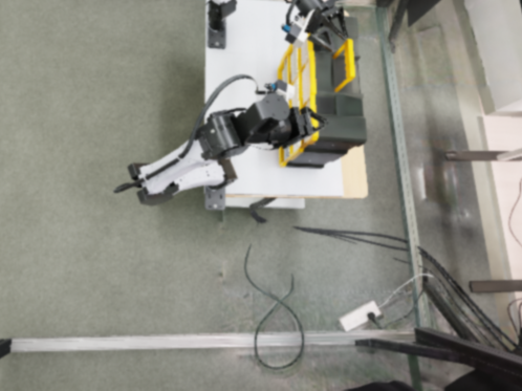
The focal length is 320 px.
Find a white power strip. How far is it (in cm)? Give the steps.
Pixel: (360, 316)
Edge pixels: (340, 324), (377, 306)
Size in pixels = sqrt((377 - 340)**2 + (324 - 306)**2) = 41 px
Physical size ~ 22.4 cm
Depth = focal length * physical size / size in pixels = 320 * 22.4 / 41 = 174.8 cm
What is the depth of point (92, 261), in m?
1.592
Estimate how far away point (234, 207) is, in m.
1.708
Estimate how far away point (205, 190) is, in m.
1.074
